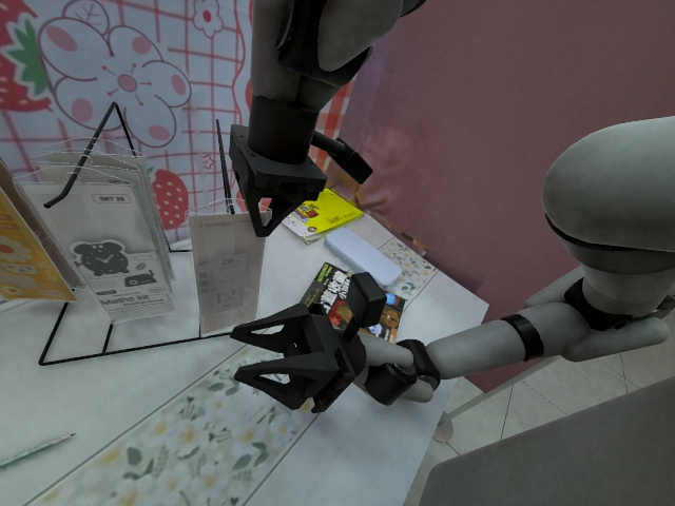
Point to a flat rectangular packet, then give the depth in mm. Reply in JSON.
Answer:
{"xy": [218, 270], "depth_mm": 305}

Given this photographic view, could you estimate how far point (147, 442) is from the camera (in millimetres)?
313

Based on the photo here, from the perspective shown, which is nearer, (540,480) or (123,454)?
(540,480)

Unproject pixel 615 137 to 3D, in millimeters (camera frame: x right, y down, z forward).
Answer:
(174, -72, 160)

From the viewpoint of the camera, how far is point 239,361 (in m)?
0.408

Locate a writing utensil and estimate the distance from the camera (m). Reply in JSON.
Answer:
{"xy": [22, 456], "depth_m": 0.276}

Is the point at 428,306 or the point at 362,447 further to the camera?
the point at 428,306

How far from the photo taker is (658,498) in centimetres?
9.7

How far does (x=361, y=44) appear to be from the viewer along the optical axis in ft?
0.461

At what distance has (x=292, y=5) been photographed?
14.1 cm

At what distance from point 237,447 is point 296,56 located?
0.424 metres

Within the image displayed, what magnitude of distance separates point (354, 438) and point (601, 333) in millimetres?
356

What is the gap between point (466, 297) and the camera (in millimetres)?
656

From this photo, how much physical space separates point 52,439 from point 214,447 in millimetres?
179

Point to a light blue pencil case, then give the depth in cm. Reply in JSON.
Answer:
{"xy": [349, 240], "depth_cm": 65.7}

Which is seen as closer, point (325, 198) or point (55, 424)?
point (55, 424)

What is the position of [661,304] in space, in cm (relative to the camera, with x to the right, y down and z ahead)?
(37.3, 5.9, 29.3)

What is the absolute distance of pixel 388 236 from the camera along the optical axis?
772mm

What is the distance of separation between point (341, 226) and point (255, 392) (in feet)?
1.562

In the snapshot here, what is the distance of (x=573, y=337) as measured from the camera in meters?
0.337
